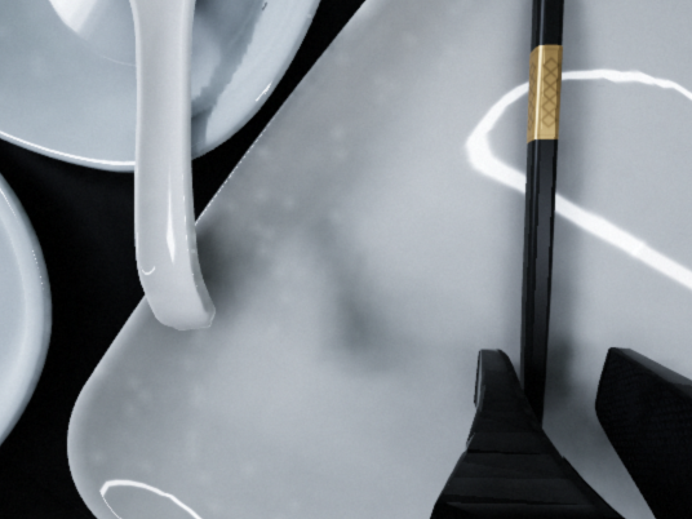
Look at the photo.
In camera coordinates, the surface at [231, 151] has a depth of 14 centimetres.
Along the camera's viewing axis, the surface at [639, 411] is 9 centimetres out.
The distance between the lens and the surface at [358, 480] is 13 centimetres.
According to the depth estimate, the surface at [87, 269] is 15 centimetres from the camera.
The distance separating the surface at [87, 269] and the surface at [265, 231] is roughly 7 centimetres.
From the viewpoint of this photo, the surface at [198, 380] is 13 centimetres away.
